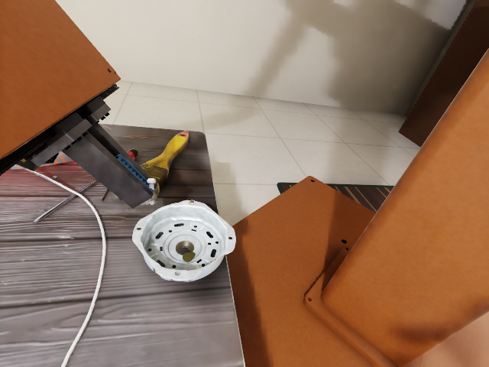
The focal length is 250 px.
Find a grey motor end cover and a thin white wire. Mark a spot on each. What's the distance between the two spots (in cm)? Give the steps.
Grey motor end cover: pixel (149, 225), depth ≈ 26.4 cm
Thin white wire: pixel (102, 261), depth ≈ 24.0 cm
Gap across the image ≈ 4.8 cm
Depth gap = 26.4 - 24.0 = 2.4 cm
Total distance = √(gap across the image² + depth gap²) = √(4.8² + 2.4²) = 5.4 cm
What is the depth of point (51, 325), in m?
0.195
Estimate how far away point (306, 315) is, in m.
0.399
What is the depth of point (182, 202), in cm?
28.8
